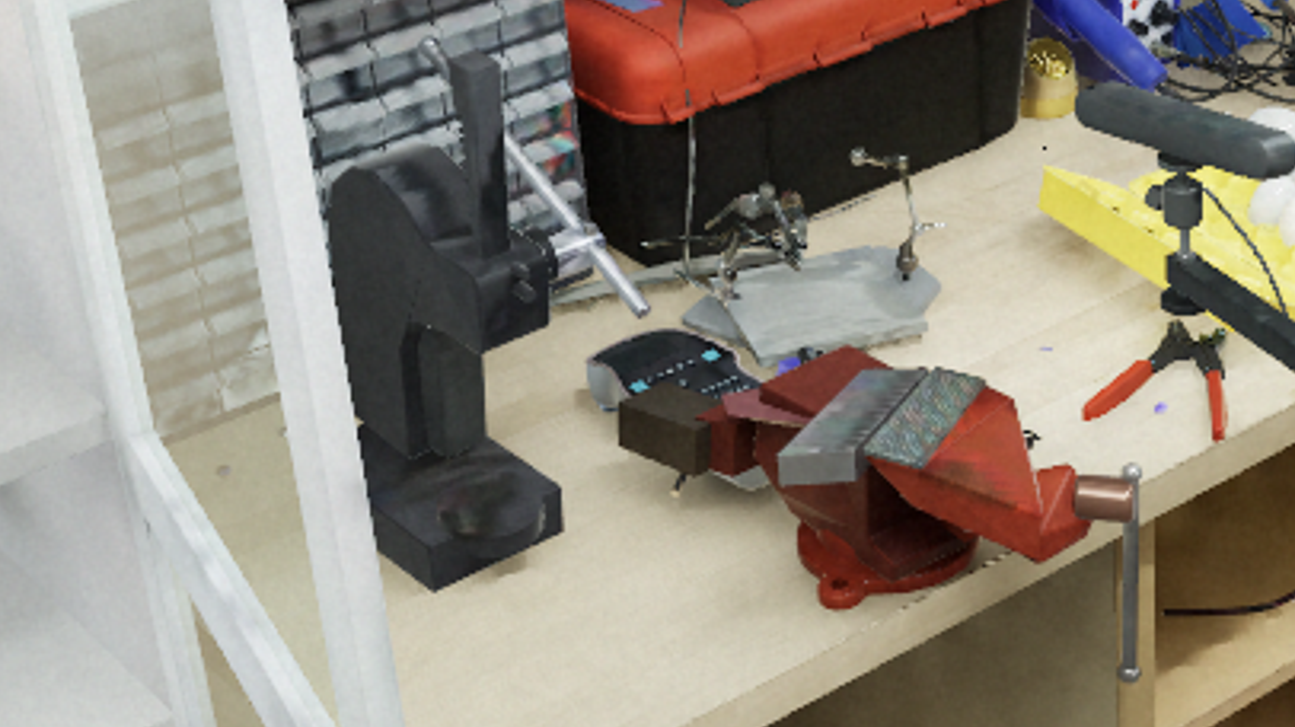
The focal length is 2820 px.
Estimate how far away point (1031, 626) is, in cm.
236.3
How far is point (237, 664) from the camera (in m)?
1.737
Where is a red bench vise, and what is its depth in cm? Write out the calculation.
Pixel: (834, 428)
Edge pixels: (866, 595), (923, 366)
Size in the image = √((923 - 866)² + (595 - 366)²) = 236 px
Actual size ≈ 17.8 cm
Distance = focal length · actual size / size in the image = 2820 · 17.8 / 236 = 212.7 cm
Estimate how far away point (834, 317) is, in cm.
238.9
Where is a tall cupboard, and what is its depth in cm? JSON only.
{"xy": [196, 279], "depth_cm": 155.3}
